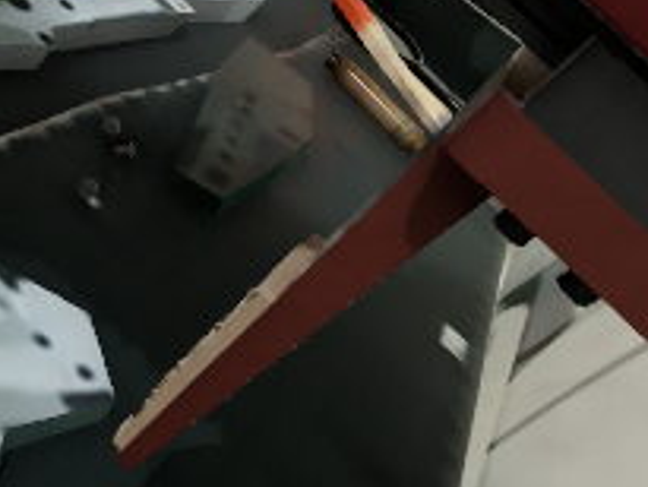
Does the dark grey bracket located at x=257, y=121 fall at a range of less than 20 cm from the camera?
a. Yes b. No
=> b.
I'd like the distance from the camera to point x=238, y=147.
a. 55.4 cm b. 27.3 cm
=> b.
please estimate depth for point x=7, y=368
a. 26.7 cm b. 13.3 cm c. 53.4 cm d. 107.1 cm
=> b.
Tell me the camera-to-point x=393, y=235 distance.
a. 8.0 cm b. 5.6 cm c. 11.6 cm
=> a.
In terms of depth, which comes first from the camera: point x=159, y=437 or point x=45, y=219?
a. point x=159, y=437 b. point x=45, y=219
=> a.
